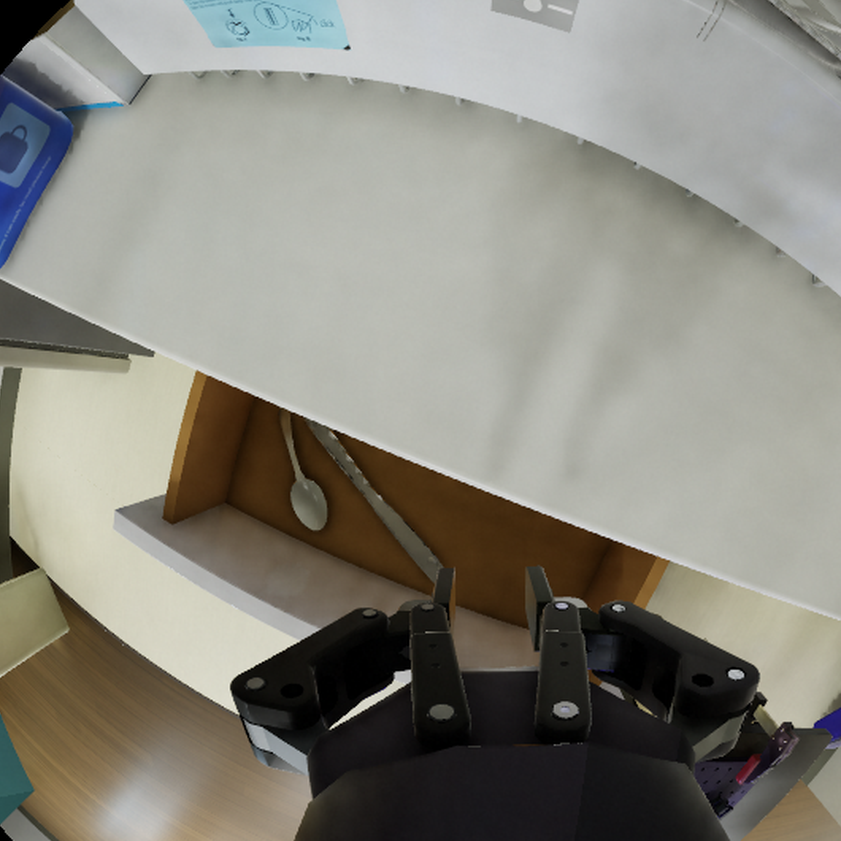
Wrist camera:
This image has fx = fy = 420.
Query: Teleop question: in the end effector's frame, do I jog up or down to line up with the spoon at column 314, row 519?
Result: In the tool frame, pointing straight at the spoon at column 314, row 519 requires the gripper to move down.
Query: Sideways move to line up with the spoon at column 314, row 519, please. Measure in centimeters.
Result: 15.8 centimeters left to line up with the spoon at column 314, row 519.
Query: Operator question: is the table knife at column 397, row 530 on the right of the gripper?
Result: No
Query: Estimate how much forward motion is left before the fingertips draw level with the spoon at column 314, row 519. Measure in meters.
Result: I'd say 0.186 meters.
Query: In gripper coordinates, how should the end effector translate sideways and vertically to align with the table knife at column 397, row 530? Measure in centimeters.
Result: Aligning the claw with the table knife at column 397, row 530 in the tool frame takes 7.9 centimeters left and 3.2 centimeters down.
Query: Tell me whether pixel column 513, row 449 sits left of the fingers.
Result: No
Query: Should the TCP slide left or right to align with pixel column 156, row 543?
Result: Left for pixel column 156, row 543.
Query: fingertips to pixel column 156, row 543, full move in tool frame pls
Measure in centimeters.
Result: The hand-frame displacement from the fingertips to pixel column 156, row 543 is 25.4 centimeters left, 1.9 centimeters down and 7.2 centimeters forward.
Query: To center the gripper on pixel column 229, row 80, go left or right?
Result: It's left for pixel column 229, row 80.
